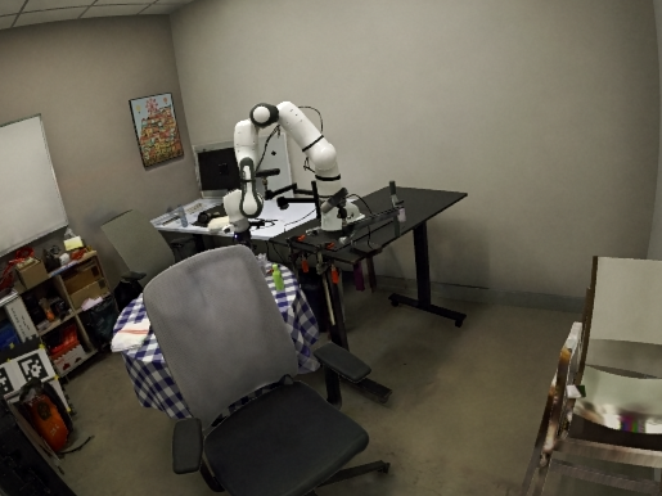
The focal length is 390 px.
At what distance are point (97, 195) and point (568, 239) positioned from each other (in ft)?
11.700

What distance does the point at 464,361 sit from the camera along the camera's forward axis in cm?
210.9

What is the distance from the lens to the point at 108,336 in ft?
8.479

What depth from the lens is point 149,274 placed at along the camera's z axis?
8.813 ft

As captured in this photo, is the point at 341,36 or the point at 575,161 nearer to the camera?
the point at 575,161

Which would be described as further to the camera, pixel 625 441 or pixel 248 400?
pixel 248 400

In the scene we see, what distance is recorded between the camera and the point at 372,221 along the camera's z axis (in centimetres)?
129.8

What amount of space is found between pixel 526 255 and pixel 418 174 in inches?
35.94

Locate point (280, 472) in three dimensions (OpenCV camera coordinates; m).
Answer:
(-0.168, 0.716, 1.091)

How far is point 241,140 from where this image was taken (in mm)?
1583

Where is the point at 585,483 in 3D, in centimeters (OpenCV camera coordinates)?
(105.8, 101.6, 117.5)

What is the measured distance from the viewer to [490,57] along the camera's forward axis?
1.955m

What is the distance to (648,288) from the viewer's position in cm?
104.2

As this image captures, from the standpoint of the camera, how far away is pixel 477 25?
190.7cm

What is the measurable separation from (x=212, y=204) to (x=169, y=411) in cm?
233.8

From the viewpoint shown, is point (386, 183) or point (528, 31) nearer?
point (528, 31)

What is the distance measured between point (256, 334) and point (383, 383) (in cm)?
102.1
